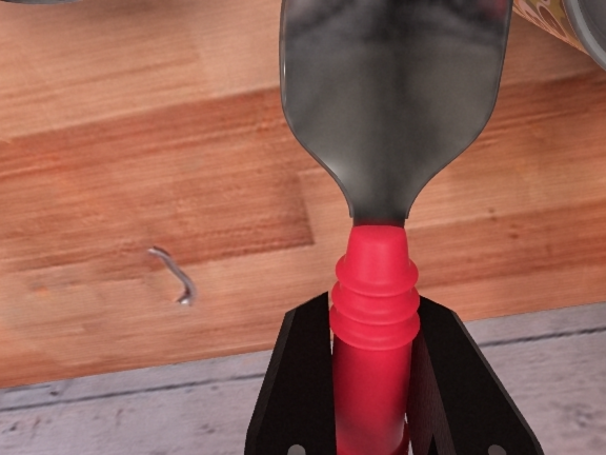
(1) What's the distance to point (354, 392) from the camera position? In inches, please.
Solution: 3.9 inches
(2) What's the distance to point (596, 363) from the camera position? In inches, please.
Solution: 7.4 inches
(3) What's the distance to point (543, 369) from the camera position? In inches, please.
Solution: 7.5 inches
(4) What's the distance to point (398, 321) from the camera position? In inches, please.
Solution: 3.5 inches
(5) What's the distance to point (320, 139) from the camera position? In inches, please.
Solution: 3.3 inches
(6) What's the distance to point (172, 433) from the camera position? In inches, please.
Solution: 8.0 inches
